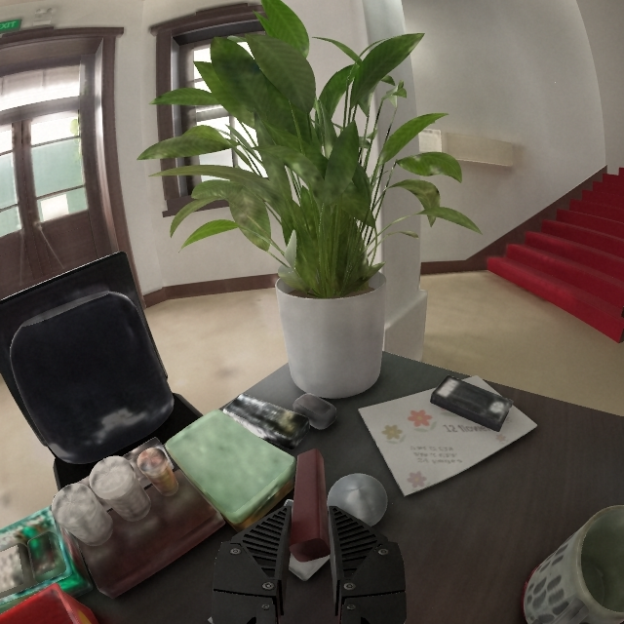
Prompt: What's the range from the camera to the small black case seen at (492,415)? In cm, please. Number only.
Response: 32.8

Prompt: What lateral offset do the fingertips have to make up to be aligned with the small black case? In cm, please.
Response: 23.3 right

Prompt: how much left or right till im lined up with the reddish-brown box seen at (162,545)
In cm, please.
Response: 13.6 left

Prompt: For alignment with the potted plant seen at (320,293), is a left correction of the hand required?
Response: no

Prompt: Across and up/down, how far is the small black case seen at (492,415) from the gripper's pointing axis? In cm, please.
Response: 23.3 right / 1.3 up

